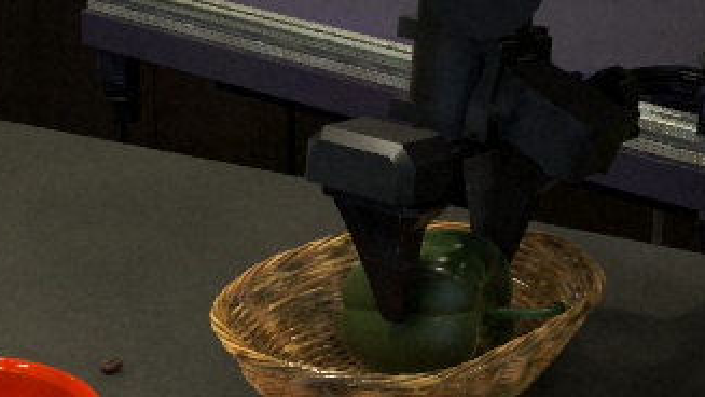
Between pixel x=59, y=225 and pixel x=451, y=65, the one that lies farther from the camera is pixel x=59, y=225.
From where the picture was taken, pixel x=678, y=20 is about 1.73 meters away.
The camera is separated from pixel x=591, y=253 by 1.38 meters.
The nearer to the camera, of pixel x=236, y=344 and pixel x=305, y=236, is pixel x=236, y=344.
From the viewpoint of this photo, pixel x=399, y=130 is 1.10 meters away.
